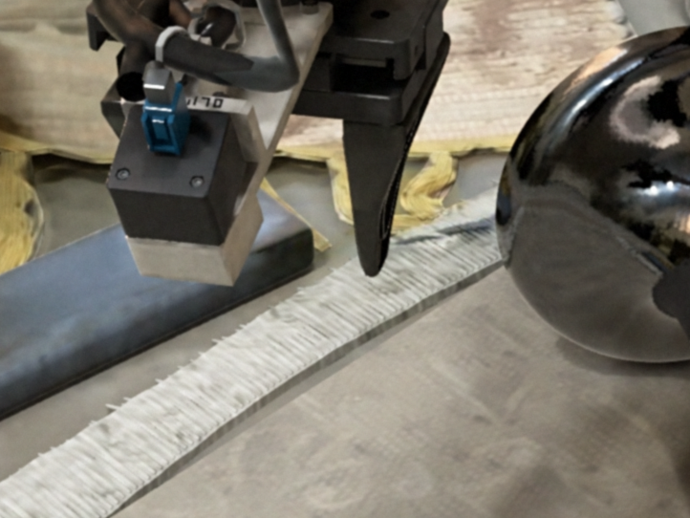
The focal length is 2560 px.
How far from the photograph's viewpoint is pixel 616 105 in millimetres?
1042

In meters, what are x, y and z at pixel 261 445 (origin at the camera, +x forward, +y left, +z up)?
(1.094, 0.036, -0.080)

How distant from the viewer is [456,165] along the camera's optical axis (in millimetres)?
1274

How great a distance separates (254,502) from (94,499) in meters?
0.069

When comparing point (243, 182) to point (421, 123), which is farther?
point (421, 123)

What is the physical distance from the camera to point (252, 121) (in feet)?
2.324

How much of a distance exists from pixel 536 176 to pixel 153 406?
0.203 metres

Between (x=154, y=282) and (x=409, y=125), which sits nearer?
(x=409, y=125)

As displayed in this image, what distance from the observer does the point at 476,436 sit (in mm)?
1093

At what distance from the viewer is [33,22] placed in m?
1.362

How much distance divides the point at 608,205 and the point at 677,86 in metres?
0.056

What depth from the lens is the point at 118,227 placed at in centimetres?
120.4

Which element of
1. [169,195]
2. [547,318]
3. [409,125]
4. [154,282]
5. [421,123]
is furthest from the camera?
[421,123]

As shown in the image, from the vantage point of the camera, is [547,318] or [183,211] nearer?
[183,211]

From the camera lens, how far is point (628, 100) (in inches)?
41.01

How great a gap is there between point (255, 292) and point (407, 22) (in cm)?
45.6

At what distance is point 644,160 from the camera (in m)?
1.043

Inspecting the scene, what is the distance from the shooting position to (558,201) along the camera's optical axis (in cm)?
105.7

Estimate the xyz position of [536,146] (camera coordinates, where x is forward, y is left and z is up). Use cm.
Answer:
(105.5, -7.9, 4.6)

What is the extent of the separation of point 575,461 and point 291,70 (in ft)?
1.489

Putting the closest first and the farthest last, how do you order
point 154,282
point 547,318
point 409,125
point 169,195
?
1. point 169,195
2. point 409,125
3. point 547,318
4. point 154,282

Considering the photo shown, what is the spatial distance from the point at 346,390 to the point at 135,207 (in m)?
0.433

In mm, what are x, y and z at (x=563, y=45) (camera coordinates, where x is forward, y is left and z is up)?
(1366, -117, 114)
